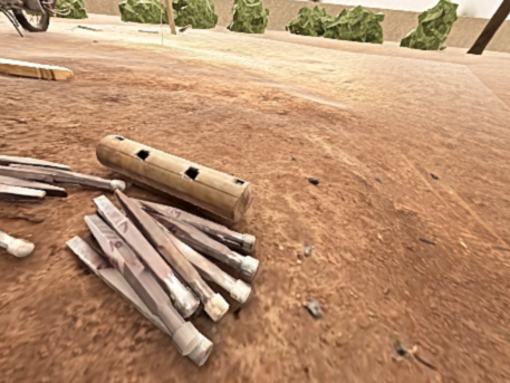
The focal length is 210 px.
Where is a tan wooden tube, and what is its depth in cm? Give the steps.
Pixel: (160, 174)
Edge pixels: (164, 191), (179, 157)
Apparent size = sqrt((179 - 164)^2 + (191 - 157)^2) = 37 px
Real size ≈ 5.8 cm
Depth = focal length * real size / apparent size = 210 * 5.8 / 37 = 32.9 cm
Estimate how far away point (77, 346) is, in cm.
19.4
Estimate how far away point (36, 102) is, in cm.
62.2
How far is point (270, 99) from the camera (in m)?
1.01
